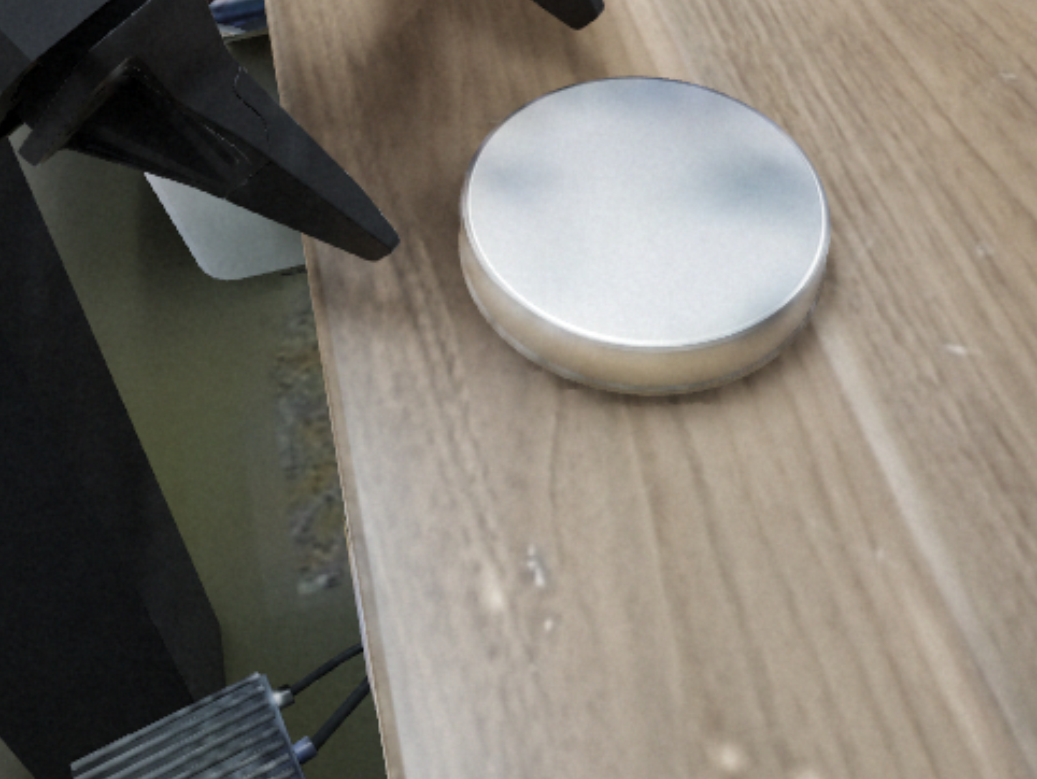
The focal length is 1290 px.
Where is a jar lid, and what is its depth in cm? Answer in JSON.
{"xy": [665, 220], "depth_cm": 28.4}
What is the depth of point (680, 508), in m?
0.254
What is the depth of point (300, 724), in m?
1.113
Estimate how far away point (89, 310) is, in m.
1.436
